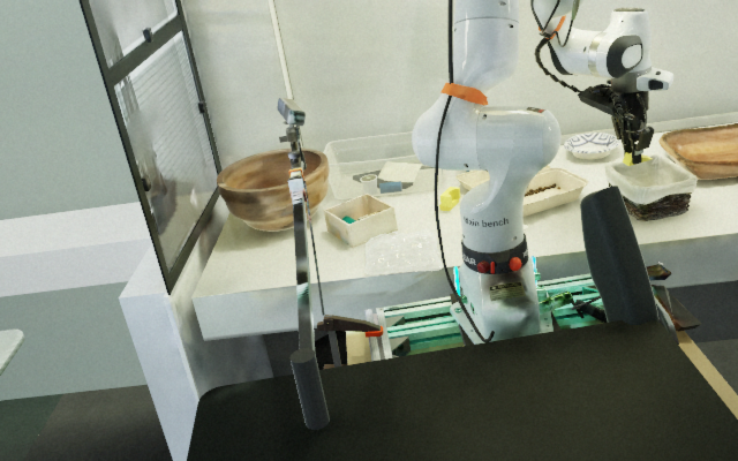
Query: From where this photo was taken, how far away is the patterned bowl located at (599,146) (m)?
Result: 2.27 meters
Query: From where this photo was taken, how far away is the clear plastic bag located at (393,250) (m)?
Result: 1.79 meters
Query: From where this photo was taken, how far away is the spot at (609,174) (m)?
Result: 1.92 meters
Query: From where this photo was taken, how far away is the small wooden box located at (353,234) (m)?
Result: 1.92 meters
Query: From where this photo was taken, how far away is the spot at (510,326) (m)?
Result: 1.37 meters
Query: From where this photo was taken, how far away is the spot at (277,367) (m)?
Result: 2.70 meters
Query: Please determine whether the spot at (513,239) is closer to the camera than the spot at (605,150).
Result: yes
